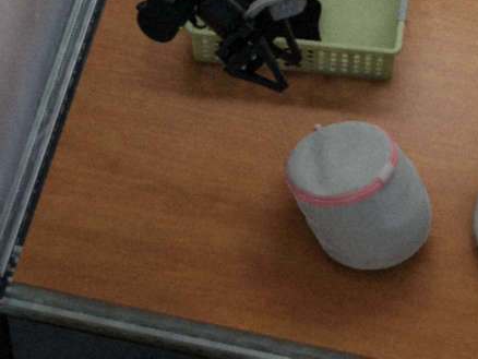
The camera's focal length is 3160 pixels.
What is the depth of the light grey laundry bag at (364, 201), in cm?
429.4
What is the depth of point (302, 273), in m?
4.20
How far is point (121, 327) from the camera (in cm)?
415.4
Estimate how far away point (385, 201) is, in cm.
412.7
